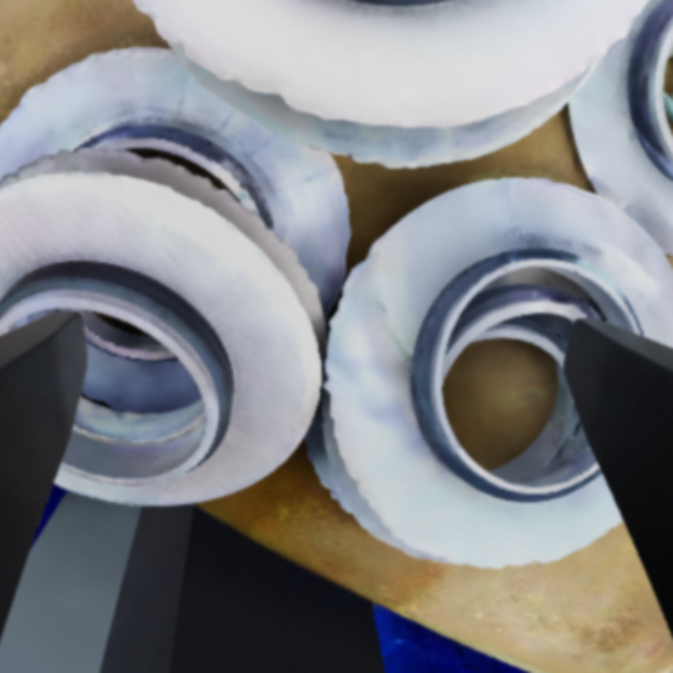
**Question:** Which is farther from the spot the photo was taken from, the white ring at (211, 291) or the spot at (296, 103)?
**Answer:** The white ring at (211, 291).

**Question:** Let me know the depth of the spot at (65, 91).
**Answer:** Approximately 16.1 cm.

**Question:** Give me the depth of the spot at (263, 336).
**Answer:** Approximately 16.2 cm.

**Question:** depth of the spot at (430, 326)
**Answer:** Approximately 16.4 cm.

**Question:** If I'm looking through this camera, how far away is the spot at (183, 299)?
**Answer:** Approximately 15.4 cm.

